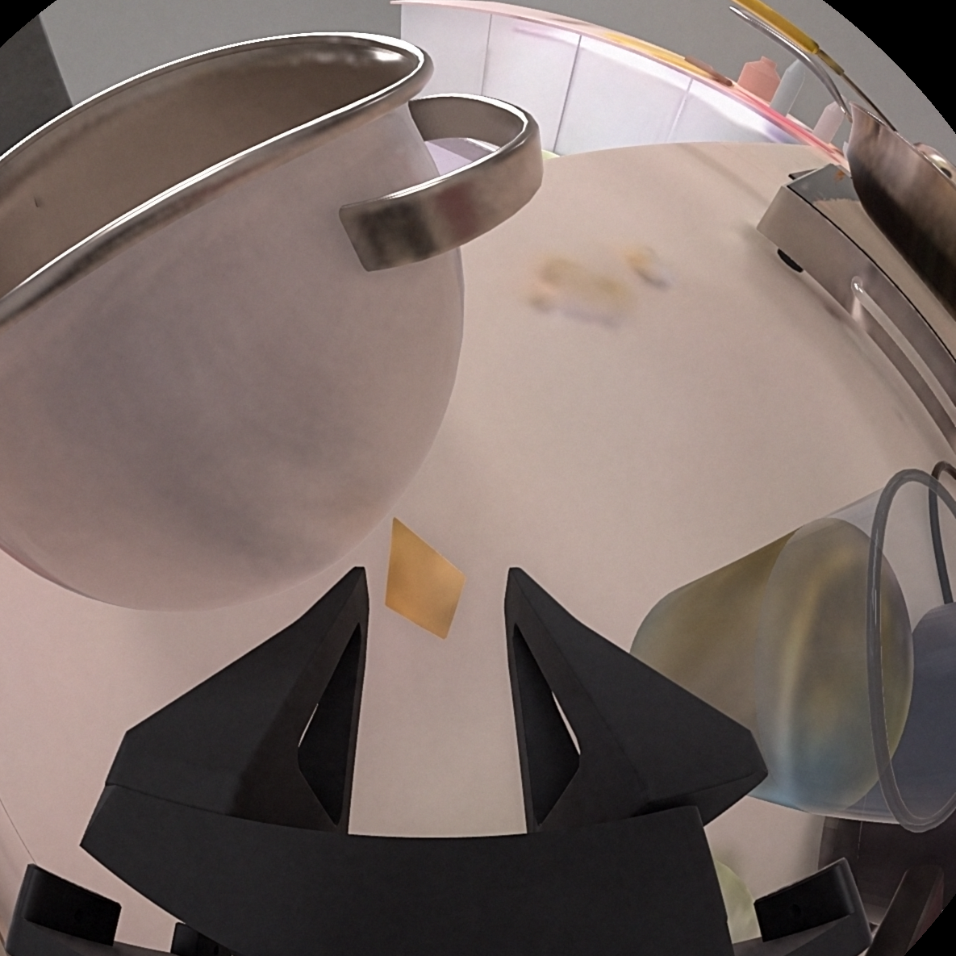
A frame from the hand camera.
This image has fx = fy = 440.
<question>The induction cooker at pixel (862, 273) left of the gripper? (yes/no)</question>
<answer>No.</answer>
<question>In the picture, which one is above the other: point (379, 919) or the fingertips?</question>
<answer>The fingertips appear above point (379, 919) in the picture.</answer>
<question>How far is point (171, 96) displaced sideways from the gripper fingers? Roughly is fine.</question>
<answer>Approximately 7 centimetres to the left.</answer>
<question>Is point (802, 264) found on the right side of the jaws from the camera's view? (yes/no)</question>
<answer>Yes.</answer>
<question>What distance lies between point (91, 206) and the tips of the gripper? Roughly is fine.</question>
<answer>15 centimetres.</answer>
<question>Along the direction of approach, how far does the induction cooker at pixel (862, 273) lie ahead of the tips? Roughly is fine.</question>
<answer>About 13 centimetres, forward only.</answer>
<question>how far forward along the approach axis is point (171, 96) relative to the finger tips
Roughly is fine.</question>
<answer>Around 2 centimetres forward.</answer>
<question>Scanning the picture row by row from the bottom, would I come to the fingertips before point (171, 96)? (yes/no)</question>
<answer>Yes.</answer>
